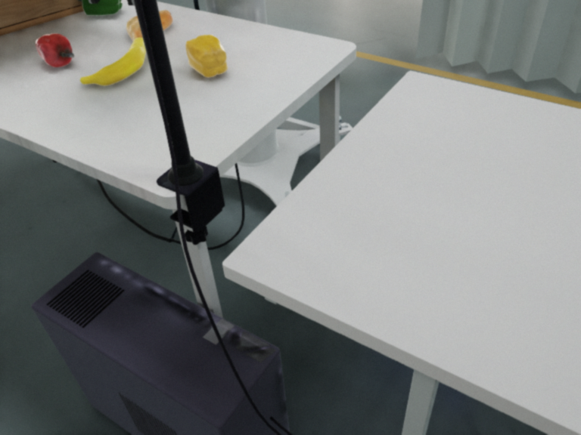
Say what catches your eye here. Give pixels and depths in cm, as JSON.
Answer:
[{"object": "banana", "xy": [103, 77], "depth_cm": 104.3}, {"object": "red bell pepper", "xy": [54, 47], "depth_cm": 110.1}, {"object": "yellow bell pepper", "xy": [204, 51], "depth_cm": 102.8}]

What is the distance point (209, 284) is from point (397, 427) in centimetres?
62.6

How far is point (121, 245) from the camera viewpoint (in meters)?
1.80

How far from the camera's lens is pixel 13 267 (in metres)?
1.75

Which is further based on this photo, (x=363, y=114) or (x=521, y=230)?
(x=363, y=114)

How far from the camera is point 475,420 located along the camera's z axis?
128.4cm

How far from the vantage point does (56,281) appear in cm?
169.6

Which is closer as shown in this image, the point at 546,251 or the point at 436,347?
the point at 436,347

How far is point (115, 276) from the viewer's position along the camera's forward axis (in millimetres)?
1125

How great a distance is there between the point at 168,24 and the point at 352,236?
0.81 m

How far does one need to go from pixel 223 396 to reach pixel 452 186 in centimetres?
51.4

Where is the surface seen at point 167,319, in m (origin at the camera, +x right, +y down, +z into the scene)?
(-0.240, 0.200, 1.034)

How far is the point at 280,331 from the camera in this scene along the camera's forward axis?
1.51m

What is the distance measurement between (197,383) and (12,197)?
4.828ft

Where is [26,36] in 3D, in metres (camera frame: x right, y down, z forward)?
(-0.636, -0.436, 1.274)

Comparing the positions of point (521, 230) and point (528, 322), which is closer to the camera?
point (528, 322)

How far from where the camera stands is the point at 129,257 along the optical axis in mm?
1756

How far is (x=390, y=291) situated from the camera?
0.64 metres
